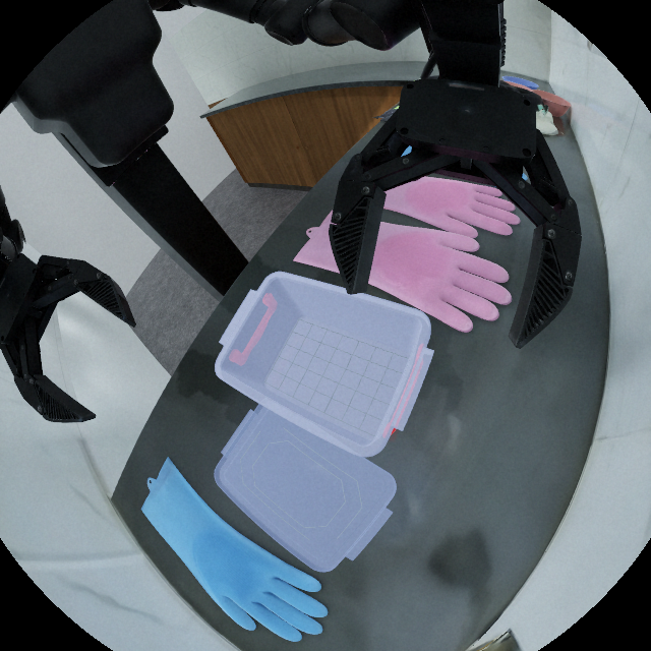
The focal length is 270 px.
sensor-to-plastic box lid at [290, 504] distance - 10.3 inches.
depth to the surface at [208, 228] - 26.8 inches.
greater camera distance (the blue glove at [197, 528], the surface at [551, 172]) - The blue glove at [197, 528].
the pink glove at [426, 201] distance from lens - 15.6 inches.
